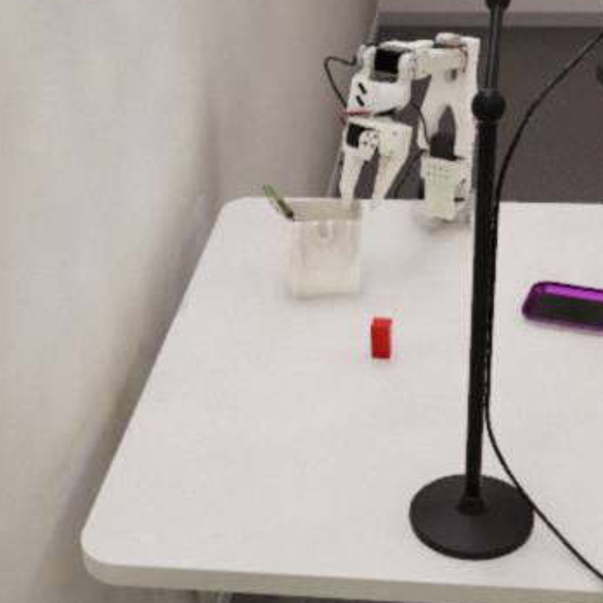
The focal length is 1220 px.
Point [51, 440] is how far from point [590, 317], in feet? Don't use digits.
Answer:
Two feet.
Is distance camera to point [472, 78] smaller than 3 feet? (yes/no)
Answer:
No.
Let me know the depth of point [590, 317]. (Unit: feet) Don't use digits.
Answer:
Four feet.
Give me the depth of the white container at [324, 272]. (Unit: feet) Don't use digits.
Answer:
Five feet.
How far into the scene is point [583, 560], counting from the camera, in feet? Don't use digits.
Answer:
Three feet.
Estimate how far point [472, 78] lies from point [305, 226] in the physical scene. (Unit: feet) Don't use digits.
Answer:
One foot.
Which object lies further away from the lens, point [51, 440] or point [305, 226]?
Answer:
Point [305, 226].
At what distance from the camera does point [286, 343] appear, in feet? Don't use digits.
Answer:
Four feet.
